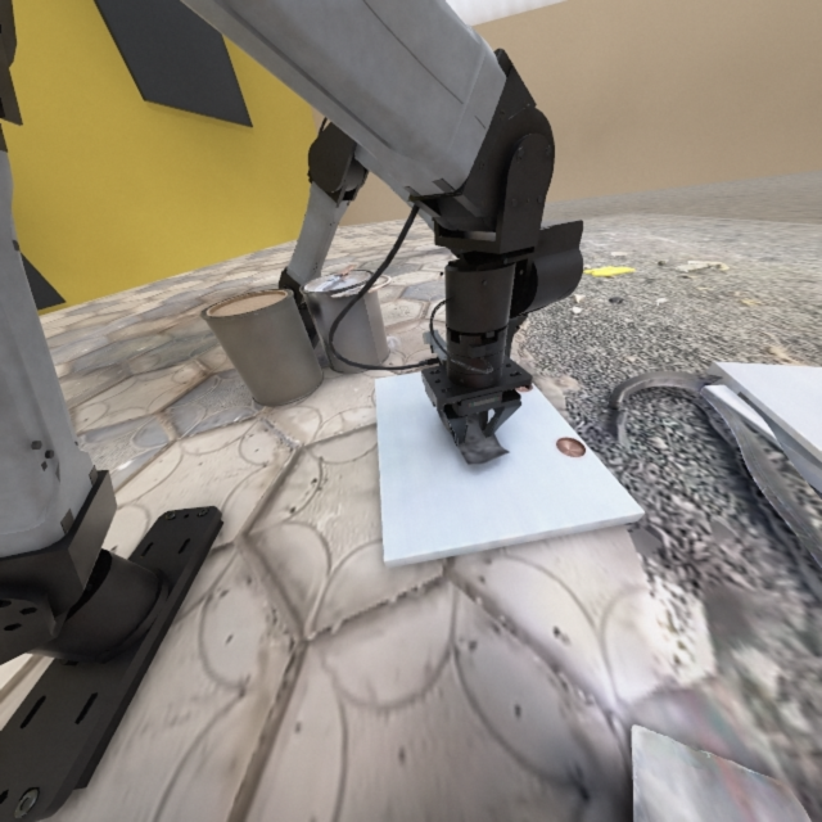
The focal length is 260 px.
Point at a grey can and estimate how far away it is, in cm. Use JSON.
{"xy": [274, 349], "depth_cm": 41.9}
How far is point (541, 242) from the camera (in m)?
0.211
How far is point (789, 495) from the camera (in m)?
0.245
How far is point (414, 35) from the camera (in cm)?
11.1
